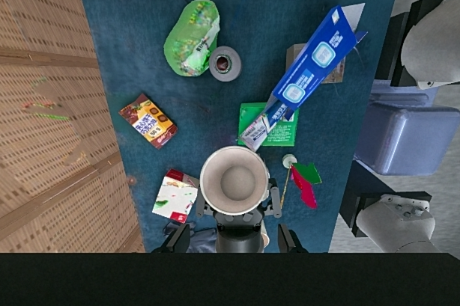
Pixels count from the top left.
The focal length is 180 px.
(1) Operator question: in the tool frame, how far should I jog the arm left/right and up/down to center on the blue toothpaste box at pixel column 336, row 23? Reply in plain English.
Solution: To center the blue toothpaste box at pixel column 336, row 23 on the tool axis, the gripper moves 167 mm right and 282 mm up.
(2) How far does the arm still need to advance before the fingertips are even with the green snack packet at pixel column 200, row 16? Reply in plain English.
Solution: The green snack packet: 225 mm.
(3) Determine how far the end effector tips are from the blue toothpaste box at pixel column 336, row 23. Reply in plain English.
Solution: Estimated at 366 mm.
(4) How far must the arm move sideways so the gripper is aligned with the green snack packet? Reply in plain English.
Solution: Looks like 80 mm left.
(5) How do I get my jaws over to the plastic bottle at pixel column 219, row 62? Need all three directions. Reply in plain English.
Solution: Roughly 46 mm left, 249 mm up and 247 mm forward.
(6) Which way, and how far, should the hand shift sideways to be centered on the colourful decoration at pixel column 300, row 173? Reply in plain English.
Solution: 149 mm right, approximately.
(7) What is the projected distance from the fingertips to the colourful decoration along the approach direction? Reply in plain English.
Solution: Around 267 mm to go.
